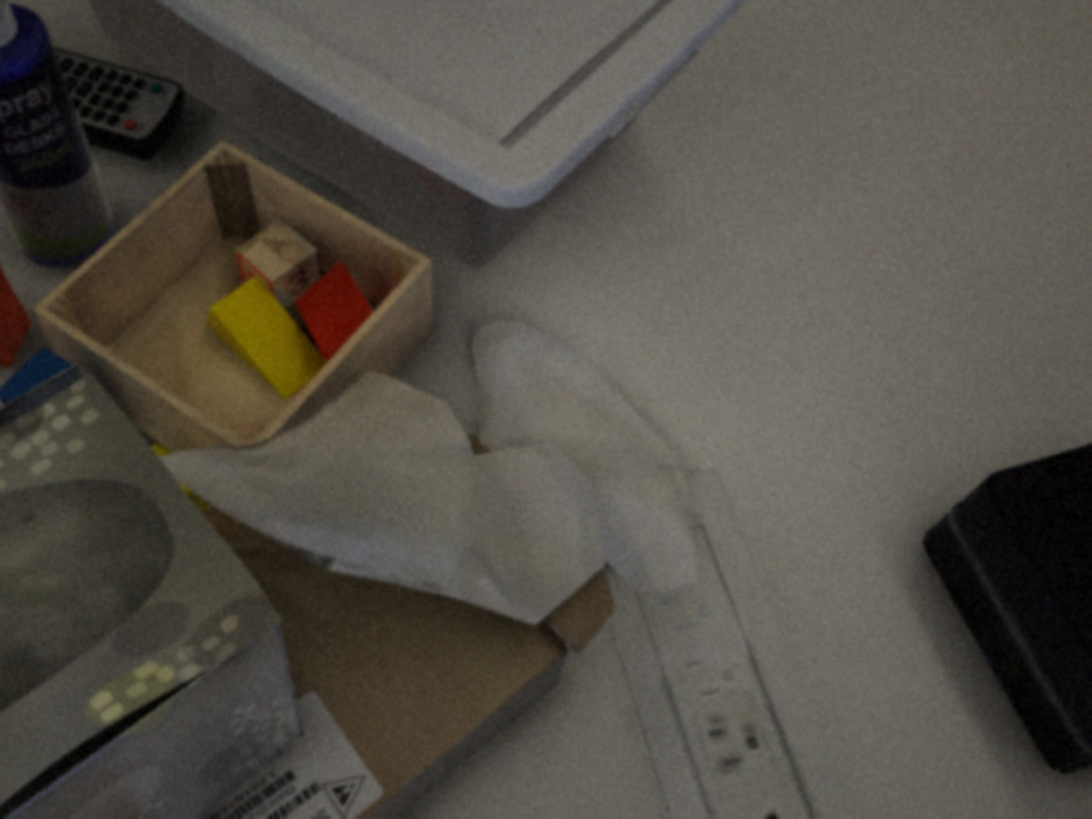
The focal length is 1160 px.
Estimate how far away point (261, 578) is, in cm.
47.0
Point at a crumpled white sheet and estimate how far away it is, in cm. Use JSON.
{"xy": [379, 500], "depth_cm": 46.1}
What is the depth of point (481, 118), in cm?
53.1
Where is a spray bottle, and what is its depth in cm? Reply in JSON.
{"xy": [53, 167], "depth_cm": 56.0}
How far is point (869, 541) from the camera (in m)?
0.544
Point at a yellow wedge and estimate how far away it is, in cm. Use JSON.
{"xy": [246, 330], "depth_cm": 57.7}
